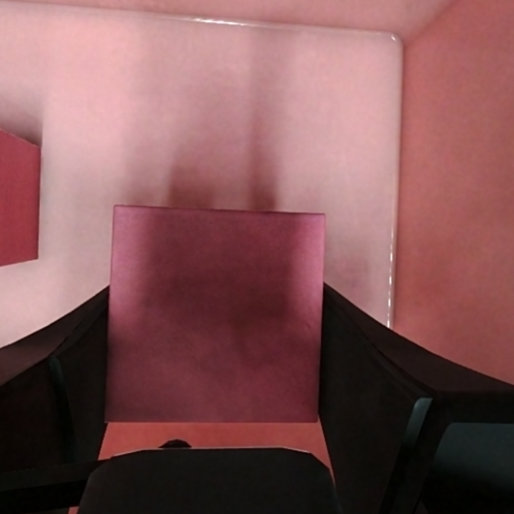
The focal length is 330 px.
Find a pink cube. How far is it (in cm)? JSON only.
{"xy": [238, 310], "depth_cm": 9.3}
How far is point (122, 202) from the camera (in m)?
0.180
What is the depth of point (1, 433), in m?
0.050
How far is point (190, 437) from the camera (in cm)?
15.5
